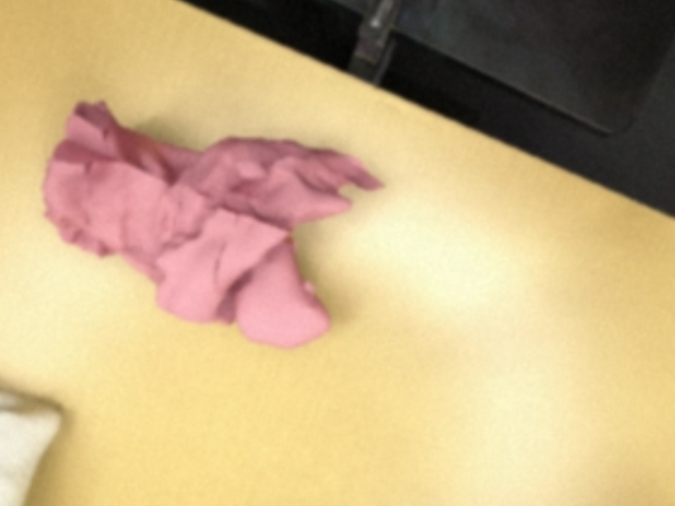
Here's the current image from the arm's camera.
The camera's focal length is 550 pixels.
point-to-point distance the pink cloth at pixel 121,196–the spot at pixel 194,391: 15 centimeters
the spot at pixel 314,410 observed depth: 40 centimeters
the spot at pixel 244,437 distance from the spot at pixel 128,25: 29 centimeters
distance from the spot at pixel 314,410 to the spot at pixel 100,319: 16 centimeters
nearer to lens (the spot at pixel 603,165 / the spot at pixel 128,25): the spot at pixel 128,25
